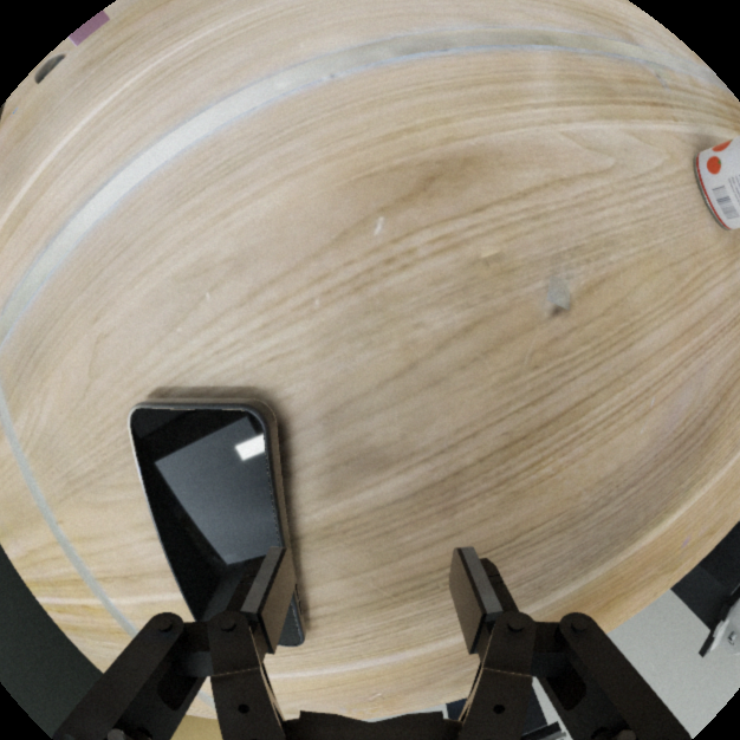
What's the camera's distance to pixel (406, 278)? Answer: The z-distance from the camera to pixel (406, 278) is 135 millimeters.
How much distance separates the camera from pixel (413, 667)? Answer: Relative to the camera, pixel (413, 667) sits at a depth of 165 millimeters.
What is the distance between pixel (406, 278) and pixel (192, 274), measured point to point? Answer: Between pixel (406, 278) and pixel (192, 274), the distance is 100 millimeters.
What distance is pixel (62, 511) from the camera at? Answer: The distance between the camera and pixel (62, 511) comes out to 153 millimeters.
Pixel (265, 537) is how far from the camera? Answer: Pixel (265, 537) sits 135 millimeters from the camera.
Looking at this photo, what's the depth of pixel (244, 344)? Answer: The depth of pixel (244, 344) is 139 millimeters.
